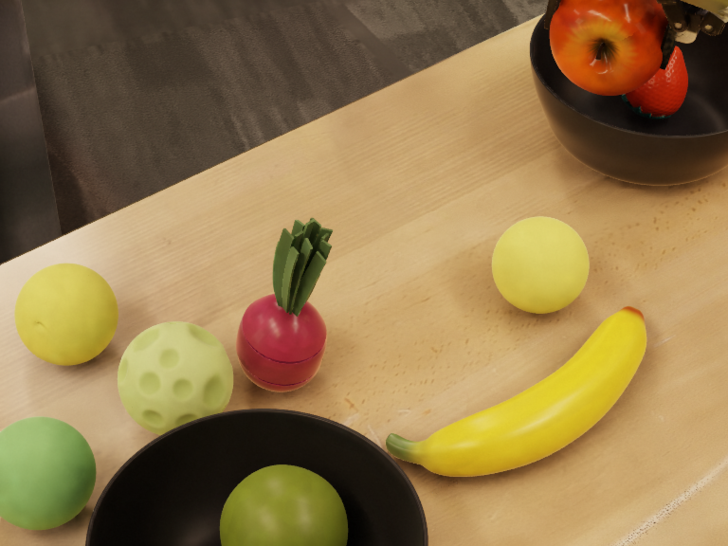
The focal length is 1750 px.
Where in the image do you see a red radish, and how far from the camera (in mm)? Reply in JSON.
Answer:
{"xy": [300, 258], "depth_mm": 950}

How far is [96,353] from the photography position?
1020 millimetres

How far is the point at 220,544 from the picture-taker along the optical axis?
94.0 cm

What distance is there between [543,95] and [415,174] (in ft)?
0.329

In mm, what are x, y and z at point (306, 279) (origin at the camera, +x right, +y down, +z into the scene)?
(-32, 3, 962)

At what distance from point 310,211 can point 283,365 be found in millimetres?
176

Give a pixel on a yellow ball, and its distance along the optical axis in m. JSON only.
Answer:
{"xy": [537, 272], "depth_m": 1.036}

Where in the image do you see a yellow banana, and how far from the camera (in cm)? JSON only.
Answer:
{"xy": [477, 450], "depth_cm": 95.7}

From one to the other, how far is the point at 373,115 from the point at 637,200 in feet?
0.637

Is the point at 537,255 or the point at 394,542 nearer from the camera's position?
the point at 394,542

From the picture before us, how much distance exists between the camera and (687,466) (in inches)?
38.94

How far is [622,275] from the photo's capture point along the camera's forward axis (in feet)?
3.613

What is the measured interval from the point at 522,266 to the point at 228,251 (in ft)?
0.638

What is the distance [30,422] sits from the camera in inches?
36.58

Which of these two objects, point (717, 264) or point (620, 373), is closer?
point (620, 373)

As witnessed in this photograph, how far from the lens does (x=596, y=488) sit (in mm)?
977

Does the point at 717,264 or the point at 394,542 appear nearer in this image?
the point at 394,542

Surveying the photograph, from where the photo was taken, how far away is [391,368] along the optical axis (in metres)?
1.041

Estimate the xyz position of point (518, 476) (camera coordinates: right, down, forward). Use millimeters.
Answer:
(87, 114, 982)

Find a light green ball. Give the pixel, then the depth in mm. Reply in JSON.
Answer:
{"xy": [174, 354], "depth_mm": 960}

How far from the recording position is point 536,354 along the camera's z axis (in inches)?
41.37
